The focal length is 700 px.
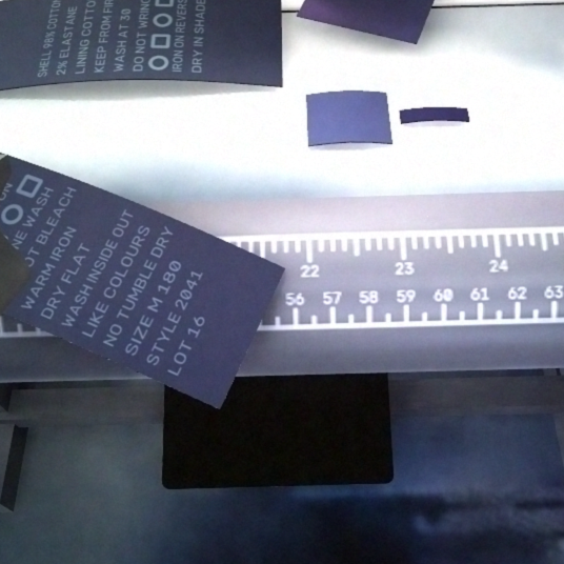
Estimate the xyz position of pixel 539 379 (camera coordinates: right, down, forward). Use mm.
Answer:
(328, 124, 880)

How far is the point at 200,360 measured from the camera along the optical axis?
17.3cm

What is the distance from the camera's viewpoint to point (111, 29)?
0.218m

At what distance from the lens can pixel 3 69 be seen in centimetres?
21.5

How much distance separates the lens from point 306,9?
0.224 metres

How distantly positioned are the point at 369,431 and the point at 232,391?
0.177 m

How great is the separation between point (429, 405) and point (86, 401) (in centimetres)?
43.4

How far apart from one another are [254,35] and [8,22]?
79 millimetres

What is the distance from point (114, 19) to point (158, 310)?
10.2 centimetres

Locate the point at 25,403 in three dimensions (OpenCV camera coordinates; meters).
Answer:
(-0.325, 0.155, 0.891)

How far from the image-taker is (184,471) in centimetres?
84.1

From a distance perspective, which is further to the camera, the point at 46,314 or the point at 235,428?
the point at 235,428

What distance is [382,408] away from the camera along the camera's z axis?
85.4 cm

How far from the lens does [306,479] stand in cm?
83.4

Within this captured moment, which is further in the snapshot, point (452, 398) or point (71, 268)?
point (452, 398)

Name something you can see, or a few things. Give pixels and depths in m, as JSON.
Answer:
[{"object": "small navy fabric scrap", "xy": [357, 108], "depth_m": 0.203}, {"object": "dark rectangular label", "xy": [91, 248], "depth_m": 0.180}, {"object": "narrow dark fabric scrap", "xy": [430, 113], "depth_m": 0.202}]

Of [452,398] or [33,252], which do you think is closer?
[33,252]

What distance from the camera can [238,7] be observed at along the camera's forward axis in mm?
225
